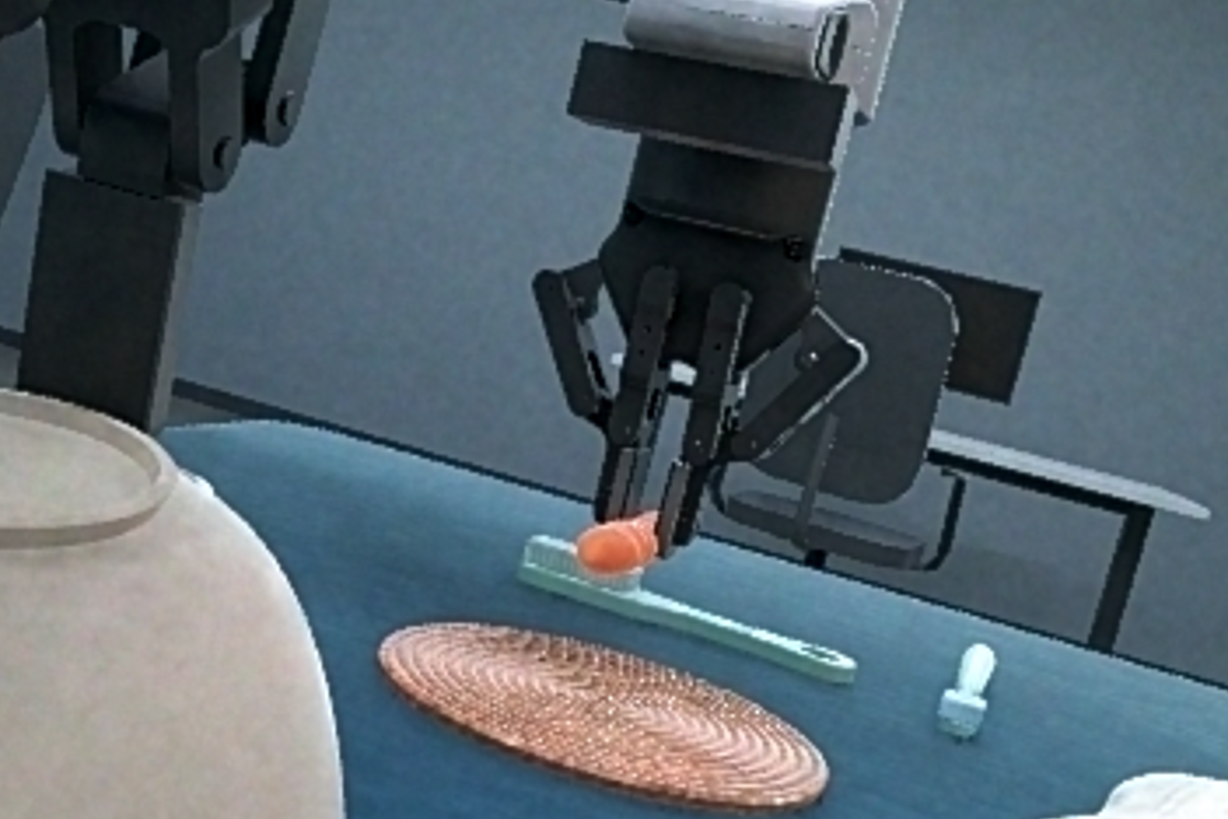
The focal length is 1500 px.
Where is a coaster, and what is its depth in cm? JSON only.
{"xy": [627, 701], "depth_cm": 53.7}
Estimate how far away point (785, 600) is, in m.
0.87
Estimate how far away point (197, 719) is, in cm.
17.4
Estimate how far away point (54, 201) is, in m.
0.21
